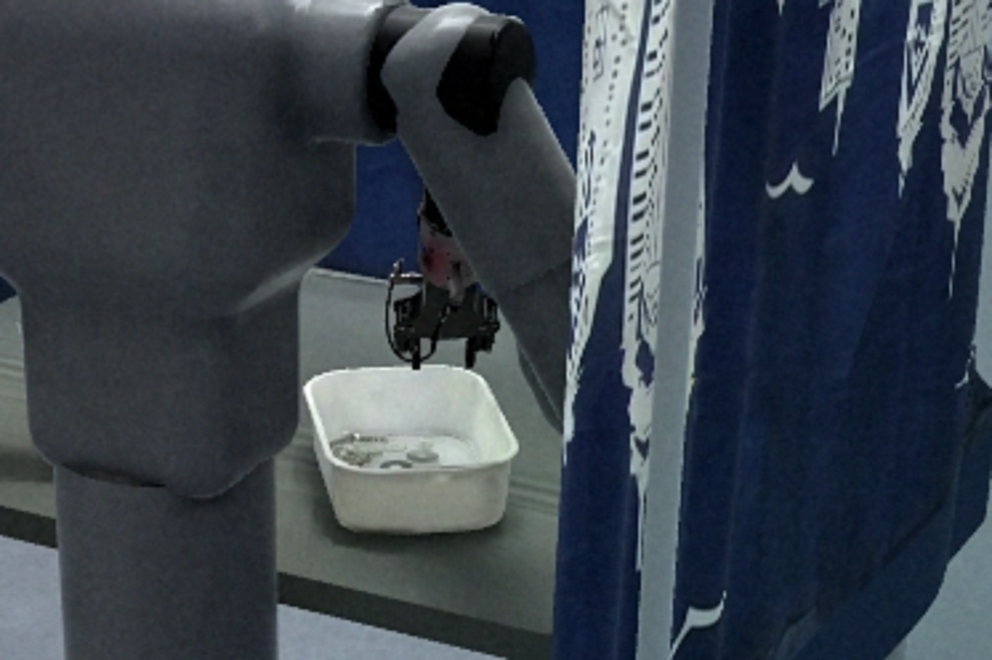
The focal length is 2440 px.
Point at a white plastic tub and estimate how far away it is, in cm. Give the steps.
Pixel: (474, 443)
Opposite edges: (317, 455), (518, 442)
Span in the image = sqrt((518 - 317)^2 + (455 - 442)^2) = 201 px
Physical span ≈ 17.7 cm
Depth = focal length * physical span / span in the image = 2440 * 17.7 / 201 = 214.9 cm
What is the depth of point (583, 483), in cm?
142.9
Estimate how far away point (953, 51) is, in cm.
183.5
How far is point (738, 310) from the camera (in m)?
1.572
